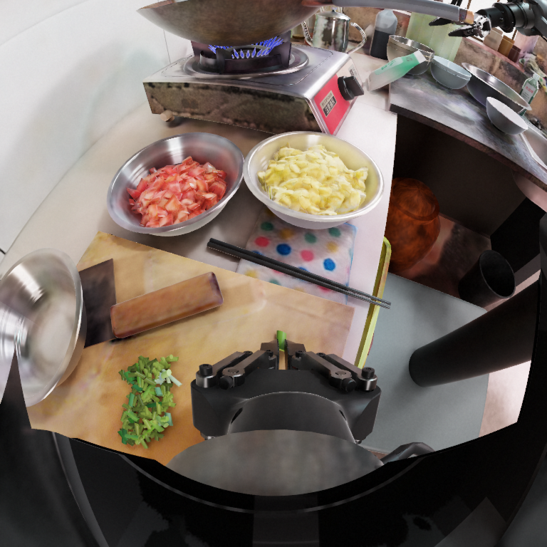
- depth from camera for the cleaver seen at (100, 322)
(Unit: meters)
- approx. 0.236 metres
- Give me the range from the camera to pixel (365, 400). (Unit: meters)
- approx. 0.107 metres
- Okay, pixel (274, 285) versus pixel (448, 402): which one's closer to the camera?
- pixel (274, 285)
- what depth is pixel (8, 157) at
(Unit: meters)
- approx. 0.263 metres
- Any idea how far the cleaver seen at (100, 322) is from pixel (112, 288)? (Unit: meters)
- approx. 0.039 metres
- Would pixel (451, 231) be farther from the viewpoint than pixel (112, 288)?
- yes
